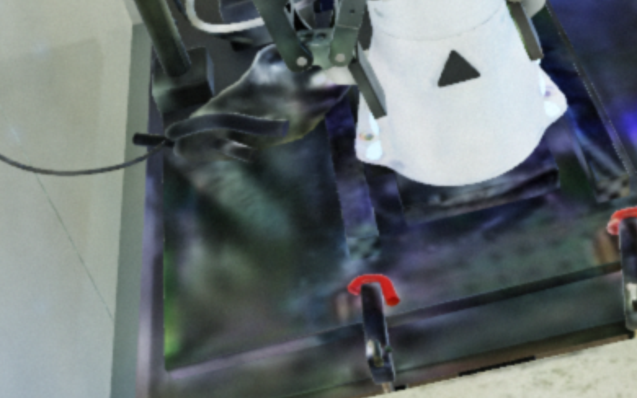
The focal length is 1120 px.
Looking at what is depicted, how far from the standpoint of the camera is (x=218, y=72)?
3.942ft

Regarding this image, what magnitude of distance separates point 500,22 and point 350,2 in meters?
0.362

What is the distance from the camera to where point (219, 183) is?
3.508ft

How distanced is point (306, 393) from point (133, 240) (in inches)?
52.32

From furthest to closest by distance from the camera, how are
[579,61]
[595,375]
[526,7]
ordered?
[579,61] → [595,375] → [526,7]

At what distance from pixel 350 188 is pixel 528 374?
0.239 m

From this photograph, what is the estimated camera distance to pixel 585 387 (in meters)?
0.826

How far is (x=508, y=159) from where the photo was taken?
0.924 m

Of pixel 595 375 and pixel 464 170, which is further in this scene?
pixel 464 170

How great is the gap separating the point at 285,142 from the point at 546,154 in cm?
26.2

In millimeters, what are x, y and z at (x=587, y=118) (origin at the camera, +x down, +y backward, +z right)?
(-71, -982, 237)

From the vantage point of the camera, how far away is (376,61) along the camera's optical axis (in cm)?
91.4

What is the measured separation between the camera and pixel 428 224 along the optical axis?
96.9cm

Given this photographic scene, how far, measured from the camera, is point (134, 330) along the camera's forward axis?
2.000 m

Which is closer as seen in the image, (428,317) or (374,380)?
(374,380)

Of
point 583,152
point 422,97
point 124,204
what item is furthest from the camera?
point 124,204

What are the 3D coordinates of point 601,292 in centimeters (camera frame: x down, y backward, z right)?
(7.5, -89.0, 22.5)

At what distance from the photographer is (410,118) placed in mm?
910

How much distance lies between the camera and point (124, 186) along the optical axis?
2296 millimetres

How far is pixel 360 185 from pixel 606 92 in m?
0.263

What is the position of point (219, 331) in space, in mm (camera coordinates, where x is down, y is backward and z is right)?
(110, -934, -82)

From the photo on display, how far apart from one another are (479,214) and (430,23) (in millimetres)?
201

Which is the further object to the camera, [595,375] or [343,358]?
[343,358]
